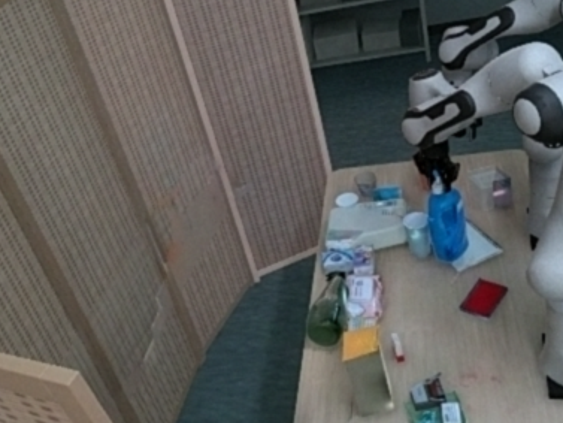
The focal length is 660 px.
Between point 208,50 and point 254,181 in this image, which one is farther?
point 254,181

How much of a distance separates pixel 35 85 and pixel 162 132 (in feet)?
2.201

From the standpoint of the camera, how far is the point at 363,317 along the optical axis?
5.903 ft

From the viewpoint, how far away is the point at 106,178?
7.239 feet

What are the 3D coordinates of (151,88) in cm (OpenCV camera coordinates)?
(-47.9, -45.1, 240.1)

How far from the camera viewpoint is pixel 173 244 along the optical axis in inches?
102.93

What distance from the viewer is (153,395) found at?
2.461 meters

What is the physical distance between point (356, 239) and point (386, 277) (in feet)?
0.480

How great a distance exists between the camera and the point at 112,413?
219.5 centimetres

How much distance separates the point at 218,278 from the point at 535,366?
5.233 feet

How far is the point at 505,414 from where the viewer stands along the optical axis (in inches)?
59.36

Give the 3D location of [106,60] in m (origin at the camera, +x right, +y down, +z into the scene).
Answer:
(-0.588, -0.507, 2.181)

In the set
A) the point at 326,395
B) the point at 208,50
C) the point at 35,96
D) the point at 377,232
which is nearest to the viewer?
the point at 326,395

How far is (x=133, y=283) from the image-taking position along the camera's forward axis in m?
2.353

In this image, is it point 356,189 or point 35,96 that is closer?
point 35,96

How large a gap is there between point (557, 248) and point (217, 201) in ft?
5.829

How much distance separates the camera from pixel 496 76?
1.291 m
